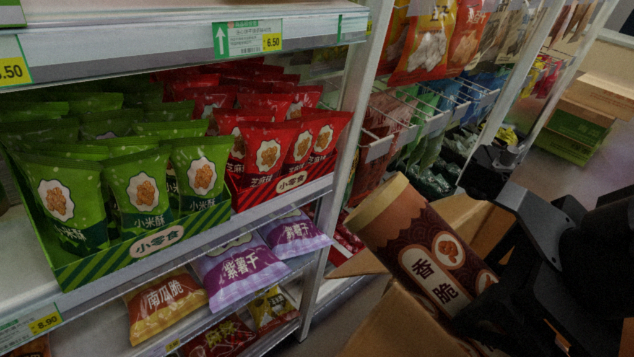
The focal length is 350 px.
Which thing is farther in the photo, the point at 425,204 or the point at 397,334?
the point at 397,334

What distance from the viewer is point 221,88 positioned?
0.547 meters

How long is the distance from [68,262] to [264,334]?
1.845ft

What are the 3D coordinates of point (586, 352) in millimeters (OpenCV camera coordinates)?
(152, 98, 200)

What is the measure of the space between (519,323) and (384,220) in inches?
4.51

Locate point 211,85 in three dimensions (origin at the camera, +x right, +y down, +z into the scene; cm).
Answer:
(-17.3, -15.3, 58.1)

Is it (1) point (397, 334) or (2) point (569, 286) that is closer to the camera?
(2) point (569, 286)

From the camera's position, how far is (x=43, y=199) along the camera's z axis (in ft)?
1.214

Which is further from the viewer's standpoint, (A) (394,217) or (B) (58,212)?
(B) (58,212)

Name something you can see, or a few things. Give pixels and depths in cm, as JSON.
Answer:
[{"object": "hanging snack bag", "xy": [436, 31], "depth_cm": 71.9}, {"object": "green crisp packet", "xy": [194, 153], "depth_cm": 42.5}]

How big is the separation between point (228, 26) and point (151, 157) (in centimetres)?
16.6

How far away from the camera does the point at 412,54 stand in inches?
27.93

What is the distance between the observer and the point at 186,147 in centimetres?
42.1

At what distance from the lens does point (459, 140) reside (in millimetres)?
1697

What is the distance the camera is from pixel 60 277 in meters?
0.372

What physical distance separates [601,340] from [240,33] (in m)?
0.382

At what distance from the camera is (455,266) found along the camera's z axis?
0.940 feet

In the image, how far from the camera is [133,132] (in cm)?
45.7
